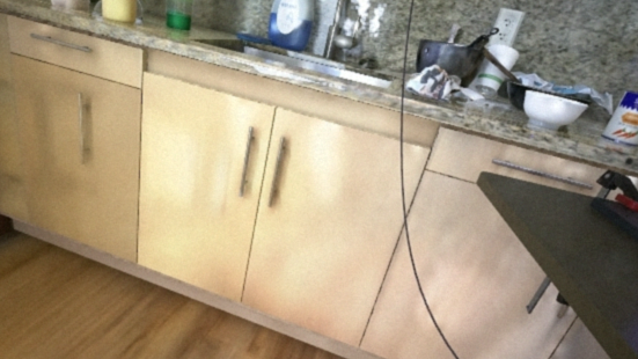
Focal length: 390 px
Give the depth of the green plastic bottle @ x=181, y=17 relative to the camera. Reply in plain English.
Looks like 125.9 cm.
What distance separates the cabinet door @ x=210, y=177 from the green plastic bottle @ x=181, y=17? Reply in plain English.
Straight line: 55.2 cm.
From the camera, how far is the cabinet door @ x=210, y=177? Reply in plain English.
109.9 cm, roughly.
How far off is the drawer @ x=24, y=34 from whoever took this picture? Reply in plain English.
109.6 cm from the camera.
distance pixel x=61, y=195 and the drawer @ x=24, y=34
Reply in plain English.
Estimated: 49.7 cm.
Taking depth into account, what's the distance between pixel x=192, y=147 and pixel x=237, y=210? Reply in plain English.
Close to 21.6 cm.
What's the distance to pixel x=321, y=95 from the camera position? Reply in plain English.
About 97.4 cm from the camera.
